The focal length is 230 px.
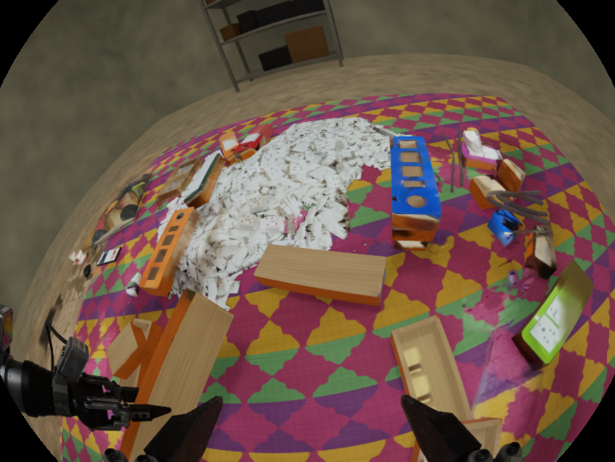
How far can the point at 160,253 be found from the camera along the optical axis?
512 millimetres

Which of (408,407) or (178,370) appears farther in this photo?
(178,370)

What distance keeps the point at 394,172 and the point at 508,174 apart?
12.59 inches

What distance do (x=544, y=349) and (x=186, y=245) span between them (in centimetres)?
75.6

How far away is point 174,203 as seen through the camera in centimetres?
77.8

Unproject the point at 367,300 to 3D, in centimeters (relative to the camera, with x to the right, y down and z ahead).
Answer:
(10.0, 11.5, 36.7)

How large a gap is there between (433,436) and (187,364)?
300 millimetres

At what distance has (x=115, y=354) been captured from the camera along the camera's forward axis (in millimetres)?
334

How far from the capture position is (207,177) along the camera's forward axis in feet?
2.113

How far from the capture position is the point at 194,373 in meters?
0.255

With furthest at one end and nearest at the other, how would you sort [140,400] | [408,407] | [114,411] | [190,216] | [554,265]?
[190,216] → [554,265] → [140,400] → [114,411] → [408,407]

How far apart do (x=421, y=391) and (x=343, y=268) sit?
24.4 cm

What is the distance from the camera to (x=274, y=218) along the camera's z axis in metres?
0.534

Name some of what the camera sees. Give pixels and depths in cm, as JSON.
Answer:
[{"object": "small wooden box", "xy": [122, 348], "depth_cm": 34.1}, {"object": "long green-rimmed box", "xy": [197, 196], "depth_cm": 60.1}, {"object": "long orange box", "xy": [173, 220], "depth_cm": 55.5}, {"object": "long wooden block", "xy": [366, 289], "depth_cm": 36.1}, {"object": "lime green box", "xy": [542, 340], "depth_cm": 19.7}]

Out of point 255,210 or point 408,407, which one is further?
point 255,210

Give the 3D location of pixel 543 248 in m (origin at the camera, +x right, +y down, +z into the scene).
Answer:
(0.455, 0.033, 0.286)

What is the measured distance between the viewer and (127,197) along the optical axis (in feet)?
2.923

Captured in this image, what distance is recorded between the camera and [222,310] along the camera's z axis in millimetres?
311
